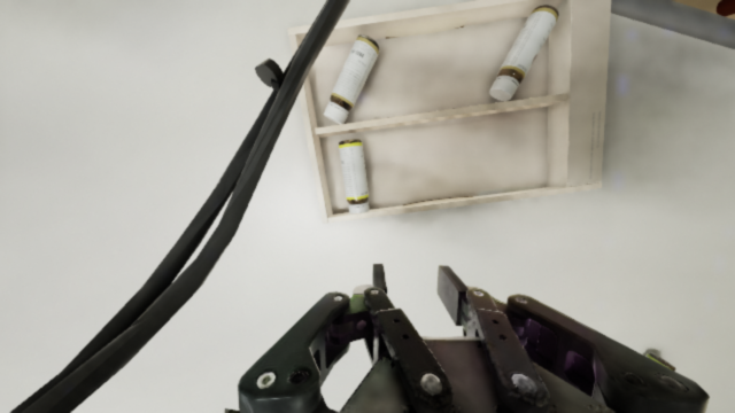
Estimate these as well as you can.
What's the depth of the white bottle at [546, 22] in this frame?
around 20.5 centimetres
Check which of the spot at pixel [279, 244] and the spot at pixel [234, 184] is farther from the camera.
the spot at pixel [279, 244]
Measure the straight-line distance from the spot at pixel [467, 263] to the white bottle at [546, 22].
around 24.6 centimetres
which one closer to camera, the spot at pixel [720, 5] or the spot at pixel [467, 263]?
the spot at pixel [467, 263]
